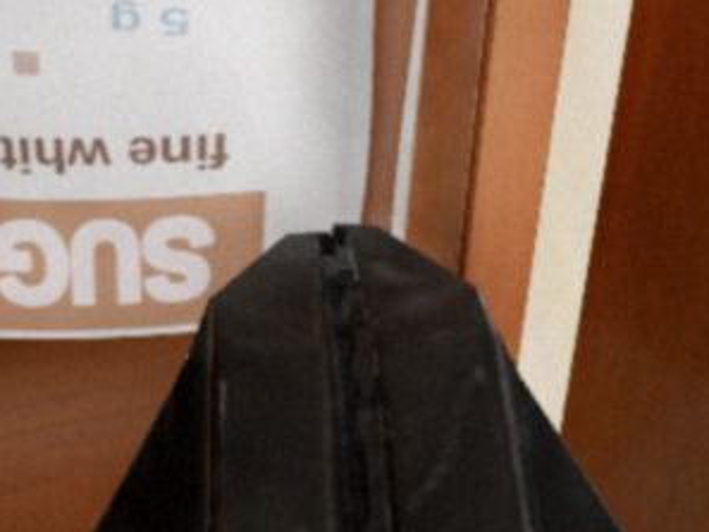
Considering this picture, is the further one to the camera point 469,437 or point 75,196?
point 75,196

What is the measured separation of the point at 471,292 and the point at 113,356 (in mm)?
57

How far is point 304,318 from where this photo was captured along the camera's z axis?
3.90 inches

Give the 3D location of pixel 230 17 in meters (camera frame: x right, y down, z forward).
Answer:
(-0.010, -0.019, 0.122)

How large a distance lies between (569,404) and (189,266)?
3.5 cm

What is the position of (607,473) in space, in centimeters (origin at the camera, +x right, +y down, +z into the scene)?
(2.0, 1.6, 12.5)

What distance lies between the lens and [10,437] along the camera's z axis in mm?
142

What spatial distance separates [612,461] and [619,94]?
0.103ft

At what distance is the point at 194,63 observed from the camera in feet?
0.41

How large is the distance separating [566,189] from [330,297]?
3.18 inches

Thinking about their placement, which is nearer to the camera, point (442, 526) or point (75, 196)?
point (442, 526)

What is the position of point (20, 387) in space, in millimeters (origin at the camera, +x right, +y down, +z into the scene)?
(-31, 11, 147)

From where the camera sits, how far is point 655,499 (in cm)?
12.2

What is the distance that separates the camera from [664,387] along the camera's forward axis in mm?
116

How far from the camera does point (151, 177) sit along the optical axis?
12.9 centimetres

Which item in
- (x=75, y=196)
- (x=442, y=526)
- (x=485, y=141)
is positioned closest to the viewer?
(x=442, y=526)

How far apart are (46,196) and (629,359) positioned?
49 millimetres

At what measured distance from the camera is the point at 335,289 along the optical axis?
0.11 m

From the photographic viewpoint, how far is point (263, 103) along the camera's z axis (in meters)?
0.13

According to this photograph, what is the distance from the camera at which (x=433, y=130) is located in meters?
0.12

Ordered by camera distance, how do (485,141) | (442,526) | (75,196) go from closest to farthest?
(442,526)
(485,141)
(75,196)
